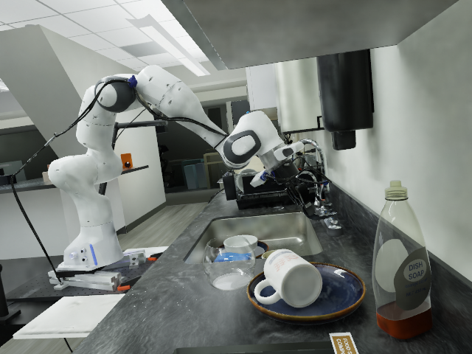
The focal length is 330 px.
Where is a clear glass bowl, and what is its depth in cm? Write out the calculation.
Position in the image: (218, 259)
Endpoints: (202, 262), (255, 262)
Span in the image = 255 - 202 = 53 px
True span ~ 11.8 cm
Depth = focal length * true span / span in the image = 330 * 11.8 / 53 = 73.5 cm
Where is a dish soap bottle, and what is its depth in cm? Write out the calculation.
Position in the image: (407, 295)
Endpoints: (399, 199), (403, 339)
Span in the image = sqrt((403 - 399)**2 + (339 - 199)**2) = 140 px
True span ~ 20.5 cm
Depth = focal length * true span / span in the image = 330 * 20.5 / 140 = 48.3 cm
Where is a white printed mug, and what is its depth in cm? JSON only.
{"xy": [300, 274], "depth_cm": 58.3}
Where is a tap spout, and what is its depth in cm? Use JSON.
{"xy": [302, 141], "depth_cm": 111.7}
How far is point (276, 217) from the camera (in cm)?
139.3
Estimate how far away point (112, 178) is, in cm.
119.2
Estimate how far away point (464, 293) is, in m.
0.43
